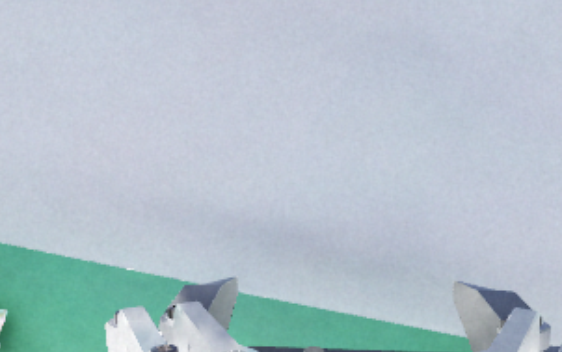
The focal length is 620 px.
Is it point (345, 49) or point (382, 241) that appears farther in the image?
point (382, 241)

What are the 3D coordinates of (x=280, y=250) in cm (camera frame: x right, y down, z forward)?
(0.0, 3.5, 29.0)

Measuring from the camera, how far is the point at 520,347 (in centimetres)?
12.4

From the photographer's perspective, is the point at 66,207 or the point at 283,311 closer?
the point at 66,207

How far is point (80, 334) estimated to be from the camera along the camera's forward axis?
13.08 inches

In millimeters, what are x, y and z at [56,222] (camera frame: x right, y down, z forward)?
(-103, 22, 291)

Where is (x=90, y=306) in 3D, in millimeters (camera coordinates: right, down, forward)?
(-100, 69, 328)

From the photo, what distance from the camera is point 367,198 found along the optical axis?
0.928 feet

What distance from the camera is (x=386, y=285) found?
29.3 cm

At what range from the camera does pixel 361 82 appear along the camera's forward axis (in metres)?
0.27

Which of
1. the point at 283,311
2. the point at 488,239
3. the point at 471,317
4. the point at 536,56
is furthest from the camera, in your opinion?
the point at 283,311

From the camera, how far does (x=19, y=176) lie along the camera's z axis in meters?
0.29

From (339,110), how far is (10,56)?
0.467 feet

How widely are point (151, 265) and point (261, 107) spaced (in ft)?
0.30

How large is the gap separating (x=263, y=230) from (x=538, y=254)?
5.17 inches

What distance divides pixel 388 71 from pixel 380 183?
0.05 metres

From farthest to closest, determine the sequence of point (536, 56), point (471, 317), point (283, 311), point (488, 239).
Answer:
point (283, 311) > point (488, 239) > point (536, 56) > point (471, 317)

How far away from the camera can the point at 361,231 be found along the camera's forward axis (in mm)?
287

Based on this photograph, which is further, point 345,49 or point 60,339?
point 60,339

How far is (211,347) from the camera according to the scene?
125 mm

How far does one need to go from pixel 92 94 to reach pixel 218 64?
5.7cm

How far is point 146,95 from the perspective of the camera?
275mm

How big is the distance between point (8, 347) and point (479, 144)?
0.869 feet
